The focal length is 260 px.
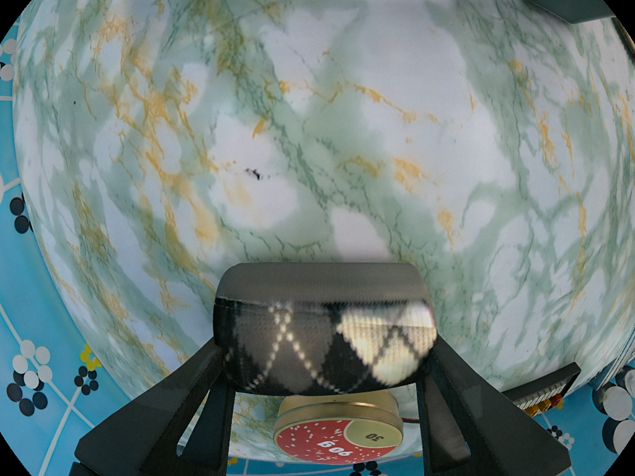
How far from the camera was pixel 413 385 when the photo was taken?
0.528 feet

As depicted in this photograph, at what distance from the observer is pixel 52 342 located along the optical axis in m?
0.161

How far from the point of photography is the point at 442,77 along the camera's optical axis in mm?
93

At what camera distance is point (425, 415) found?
7.4 cm

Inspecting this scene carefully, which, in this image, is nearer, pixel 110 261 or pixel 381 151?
pixel 381 151

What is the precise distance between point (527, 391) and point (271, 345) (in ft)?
0.829

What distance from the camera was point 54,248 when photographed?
0.143 m

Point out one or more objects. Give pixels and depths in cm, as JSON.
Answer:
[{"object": "black rectangular tray", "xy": [545, 397], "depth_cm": 15.0}]

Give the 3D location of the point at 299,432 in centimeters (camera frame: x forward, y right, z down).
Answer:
(13.9, -1.2, 13.2)

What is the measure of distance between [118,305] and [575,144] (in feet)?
1.115

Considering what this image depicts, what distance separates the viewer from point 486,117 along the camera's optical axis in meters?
0.097

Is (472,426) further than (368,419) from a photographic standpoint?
No

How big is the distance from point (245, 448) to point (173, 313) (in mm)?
211

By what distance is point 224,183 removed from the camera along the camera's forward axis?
117 millimetres

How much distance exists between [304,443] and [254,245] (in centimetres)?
14.9

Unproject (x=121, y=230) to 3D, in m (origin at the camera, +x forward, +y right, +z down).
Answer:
(0.130, -0.125, -0.005)

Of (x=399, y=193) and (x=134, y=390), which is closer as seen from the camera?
(x=399, y=193)

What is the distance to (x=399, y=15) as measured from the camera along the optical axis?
0.083 m
